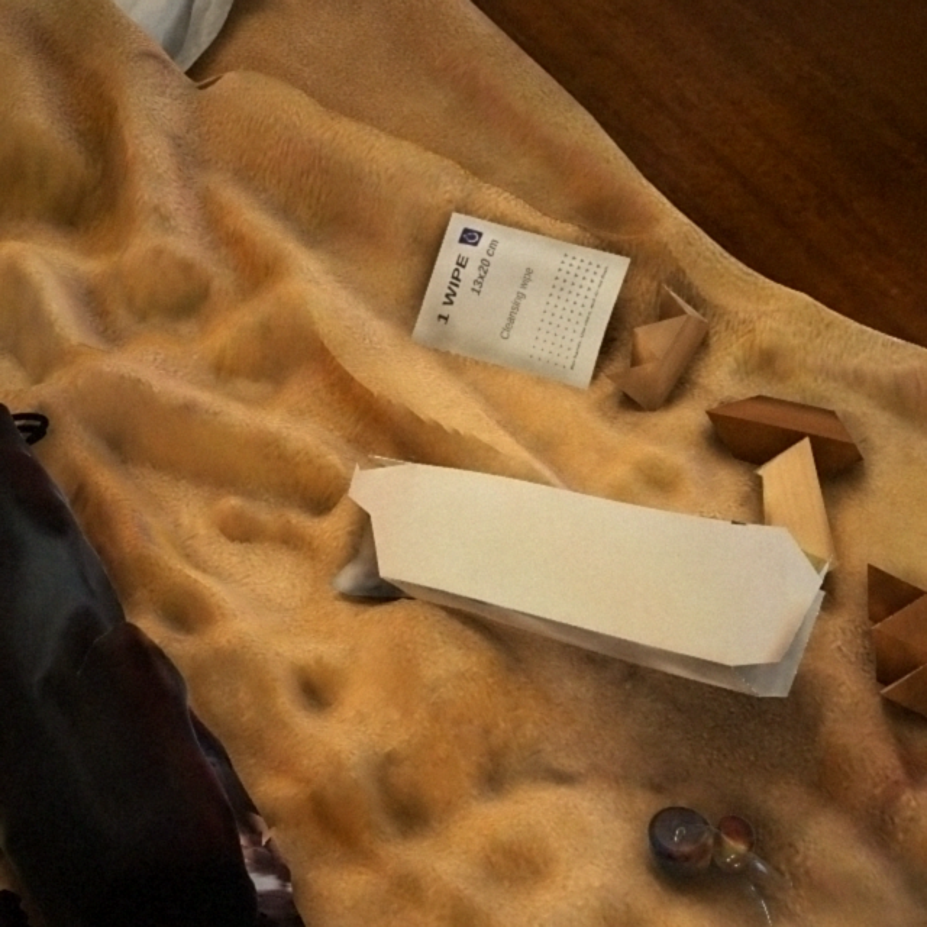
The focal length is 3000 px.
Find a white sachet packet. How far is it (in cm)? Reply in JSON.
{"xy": [490, 291], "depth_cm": 126.6}
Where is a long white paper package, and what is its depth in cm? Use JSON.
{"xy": [680, 567], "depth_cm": 110.4}
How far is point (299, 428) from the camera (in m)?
1.22
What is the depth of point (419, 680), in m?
1.12
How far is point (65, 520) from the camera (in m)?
1.14
